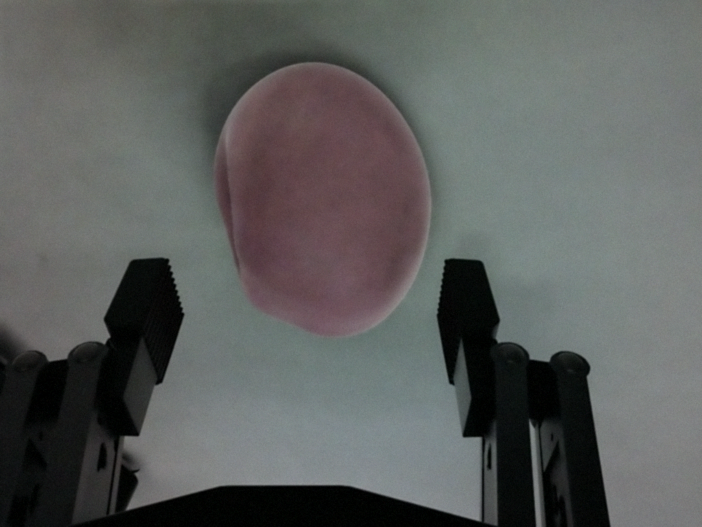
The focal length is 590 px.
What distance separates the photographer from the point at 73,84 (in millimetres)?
171

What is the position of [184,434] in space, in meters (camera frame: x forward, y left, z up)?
(0.288, 0.082, -0.084)

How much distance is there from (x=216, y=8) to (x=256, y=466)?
0.219 meters

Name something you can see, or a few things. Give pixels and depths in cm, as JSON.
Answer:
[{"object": "pink peach", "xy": [316, 145], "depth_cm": 12.0}]

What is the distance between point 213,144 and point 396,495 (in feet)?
0.611

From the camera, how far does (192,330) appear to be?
0.232 meters

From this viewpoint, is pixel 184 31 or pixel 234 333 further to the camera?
pixel 234 333

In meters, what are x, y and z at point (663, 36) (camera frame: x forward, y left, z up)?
(0.124, -0.066, 0.048)

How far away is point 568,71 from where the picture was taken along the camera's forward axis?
0.133 meters

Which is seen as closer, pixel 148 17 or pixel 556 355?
pixel 556 355

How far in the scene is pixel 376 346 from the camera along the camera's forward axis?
0.211 m

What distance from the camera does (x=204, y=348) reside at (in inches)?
9.37

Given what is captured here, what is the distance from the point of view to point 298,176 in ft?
0.393

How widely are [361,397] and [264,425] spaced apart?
5.7cm

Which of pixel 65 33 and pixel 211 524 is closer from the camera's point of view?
pixel 211 524

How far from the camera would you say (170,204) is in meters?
0.192

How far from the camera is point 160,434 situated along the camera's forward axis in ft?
0.967

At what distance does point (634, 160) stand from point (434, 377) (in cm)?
10.4
